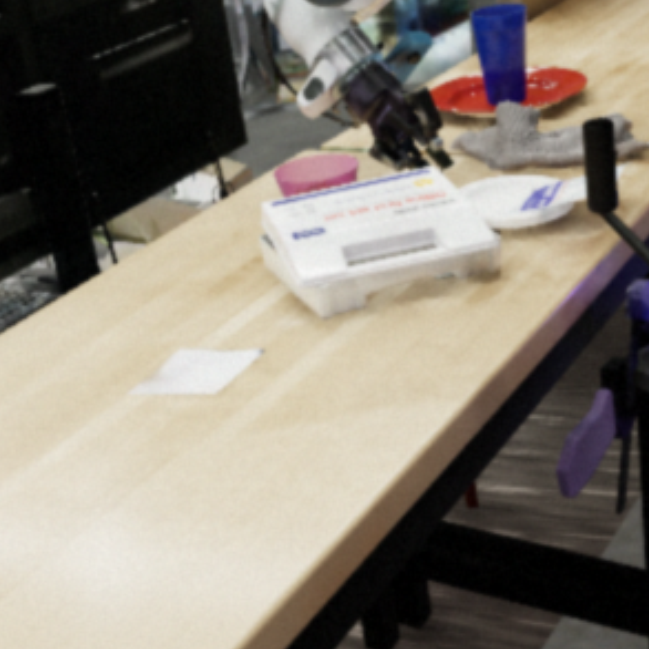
In terms of distance to the camera, which is greater: the blue cup at (499, 29) or the white paper at (196, 364)?

The blue cup is more distant.

Estimate depth: the grey cloth at (514, 136). In m, please.

About 1.77 m.

Now determine: the spot at pixel (147, 424) or the spot at pixel (413, 211), which is farther from the camera?

Looks like the spot at pixel (413, 211).

distance camera the spot at pixel (211, 362)
In m, please.

The spot at pixel (211, 362) sits about 1.32 m away.

Verify: the spot at pixel (610, 23) has smaller depth from the camera than the spot at pixel (645, 619).

no

